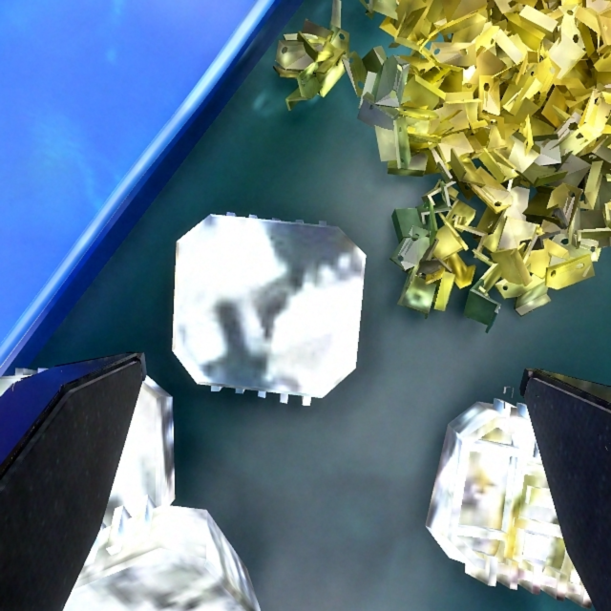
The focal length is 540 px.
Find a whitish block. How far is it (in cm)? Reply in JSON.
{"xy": [230, 278], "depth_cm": 13.2}
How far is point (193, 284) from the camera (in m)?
0.13
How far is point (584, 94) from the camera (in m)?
0.14
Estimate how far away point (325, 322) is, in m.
0.13
